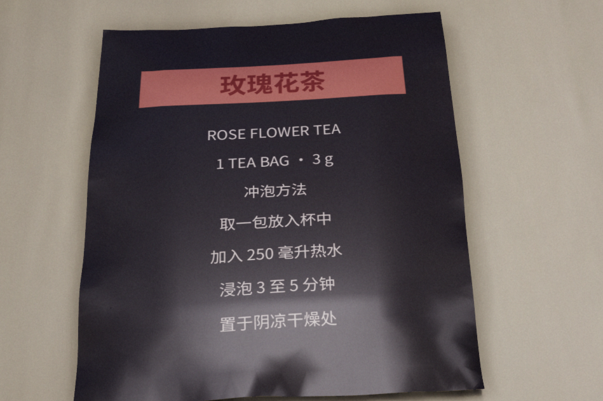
1. What's the depth to the black packet at column 260, row 269?
~18.7 cm
2. Could you tell me whether the black packet at column 260, row 269 would fit into a gap 20 cm wide? (yes/no)
Yes
